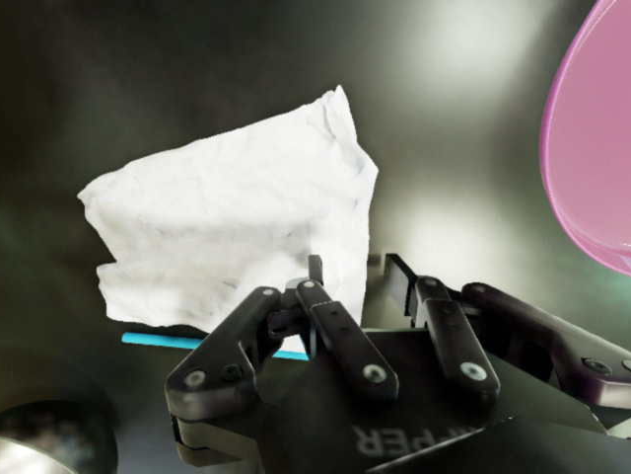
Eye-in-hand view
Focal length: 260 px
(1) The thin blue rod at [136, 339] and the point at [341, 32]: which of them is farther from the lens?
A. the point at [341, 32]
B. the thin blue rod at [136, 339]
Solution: B.
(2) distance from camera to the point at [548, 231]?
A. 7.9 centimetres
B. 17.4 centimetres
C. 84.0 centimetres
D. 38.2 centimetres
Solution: B.
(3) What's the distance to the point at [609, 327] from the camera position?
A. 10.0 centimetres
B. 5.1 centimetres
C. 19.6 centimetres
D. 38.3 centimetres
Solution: C.
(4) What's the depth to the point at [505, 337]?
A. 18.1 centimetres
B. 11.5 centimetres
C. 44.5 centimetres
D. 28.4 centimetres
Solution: B.
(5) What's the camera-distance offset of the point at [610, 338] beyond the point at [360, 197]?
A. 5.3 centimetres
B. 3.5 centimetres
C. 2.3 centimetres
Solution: B.
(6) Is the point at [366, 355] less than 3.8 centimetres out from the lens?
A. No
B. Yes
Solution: A.
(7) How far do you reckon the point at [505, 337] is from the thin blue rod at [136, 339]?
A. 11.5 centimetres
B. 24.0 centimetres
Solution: B.
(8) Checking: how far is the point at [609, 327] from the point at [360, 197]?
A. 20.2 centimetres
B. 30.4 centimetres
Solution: A.
